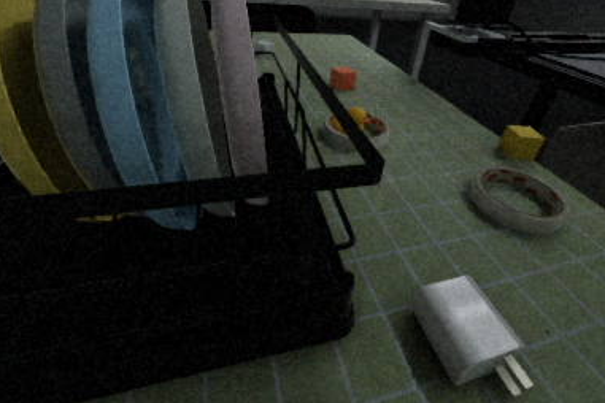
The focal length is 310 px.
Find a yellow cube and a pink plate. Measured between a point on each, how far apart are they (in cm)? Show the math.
Yellow cube: pixel (516, 142), depth: about 40.4 cm
Pink plate: pixel (242, 80), depth: about 17.0 cm
Offset across the image: about 29.9 cm
Depth offset = 40.4 - 17.0 = 23.4 cm
Distance = sqrt(offset across the image^2 + depth offset^2) = sqrt(29.9^2 + 23.4^2) = 38.0 cm
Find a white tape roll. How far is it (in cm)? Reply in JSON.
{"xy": [539, 188], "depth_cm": 34.6}
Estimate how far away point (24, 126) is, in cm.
17.7
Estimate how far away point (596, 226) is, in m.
0.32
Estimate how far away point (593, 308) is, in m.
0.24
